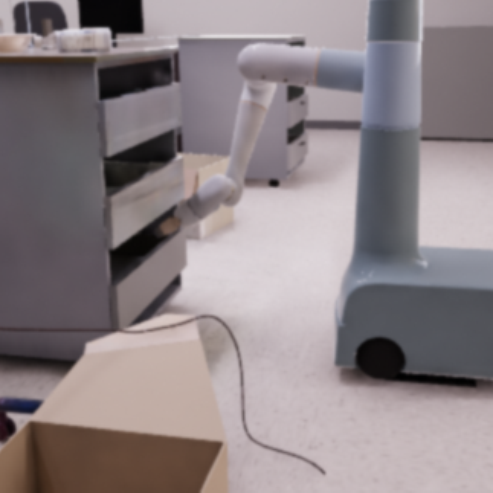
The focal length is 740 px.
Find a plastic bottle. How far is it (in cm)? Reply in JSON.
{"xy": [67, 35], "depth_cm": 194.2}
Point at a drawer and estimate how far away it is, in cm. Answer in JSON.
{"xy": [130, 196], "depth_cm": 199.1}
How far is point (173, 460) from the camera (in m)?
1.19
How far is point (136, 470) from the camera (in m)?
1.21
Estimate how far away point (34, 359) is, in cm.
213.5
